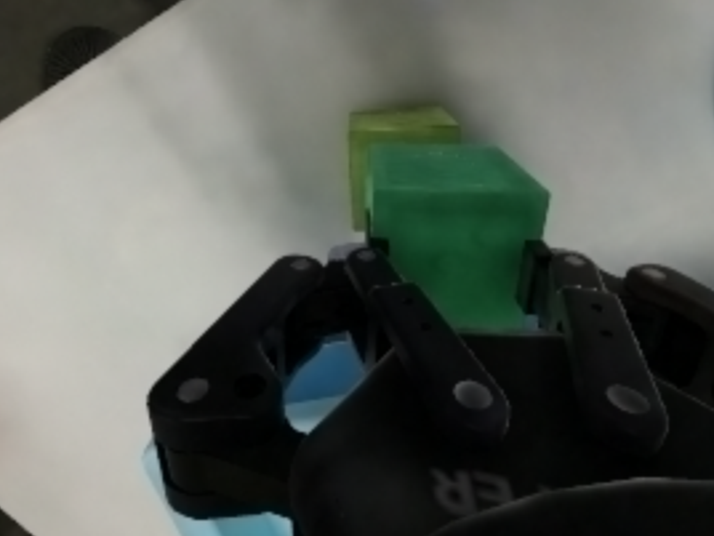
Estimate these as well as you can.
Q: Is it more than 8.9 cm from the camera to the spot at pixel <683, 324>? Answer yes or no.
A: yes
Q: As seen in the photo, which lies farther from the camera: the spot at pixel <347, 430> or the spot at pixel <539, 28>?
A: the spot at pixel <539, 28>
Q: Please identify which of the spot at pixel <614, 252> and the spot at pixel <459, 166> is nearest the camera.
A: the spot at pixel <459, 166>
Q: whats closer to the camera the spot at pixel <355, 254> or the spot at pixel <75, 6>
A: the spot at pixel <355, 254>
